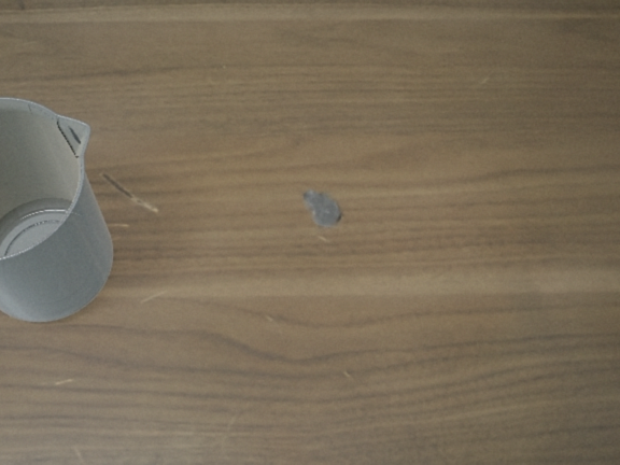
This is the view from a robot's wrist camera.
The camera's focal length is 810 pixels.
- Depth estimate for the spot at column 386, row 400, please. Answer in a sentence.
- It's roughly 15.4 in from the lens.
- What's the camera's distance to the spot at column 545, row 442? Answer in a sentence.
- The spot at column 545, row 442 sits about 15.2 in away.
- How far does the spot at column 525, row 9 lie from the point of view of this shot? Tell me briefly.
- About 19.4 in from the camera.
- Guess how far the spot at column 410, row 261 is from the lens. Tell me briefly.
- Close to 16.6 in.
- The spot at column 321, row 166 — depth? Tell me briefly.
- Maybe 17.4 in.
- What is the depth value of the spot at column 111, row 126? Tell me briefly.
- Roughly 17.6 in.
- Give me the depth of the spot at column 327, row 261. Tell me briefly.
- Roughly 16.5 in from the viewpoint.
